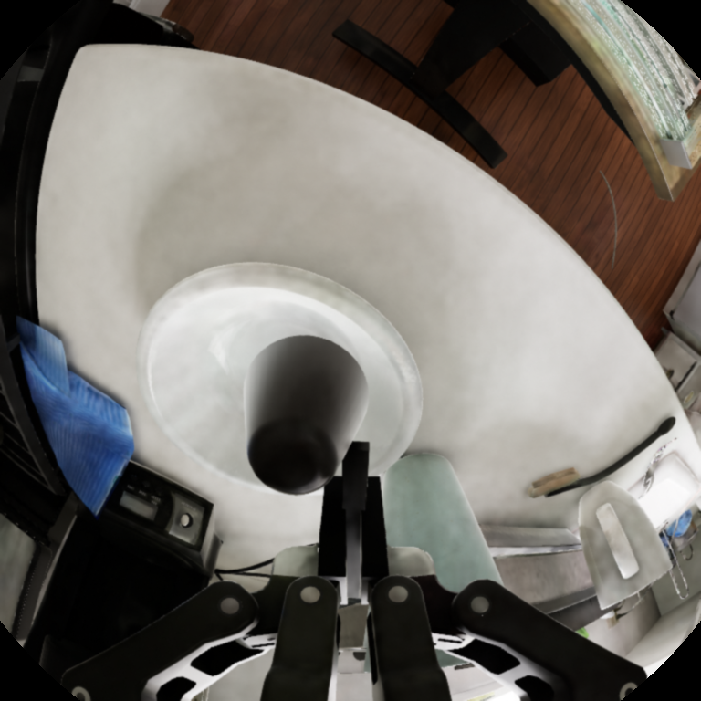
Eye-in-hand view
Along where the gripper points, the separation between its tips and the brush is 9.5 centimetres.
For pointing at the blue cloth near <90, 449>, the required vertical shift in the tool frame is down.
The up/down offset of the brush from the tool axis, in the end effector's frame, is 11.7 centimetres down.
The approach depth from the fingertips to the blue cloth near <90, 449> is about 8.0 centimetres.
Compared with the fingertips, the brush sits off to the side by 21.0 centimetres right.
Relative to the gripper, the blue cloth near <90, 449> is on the left.
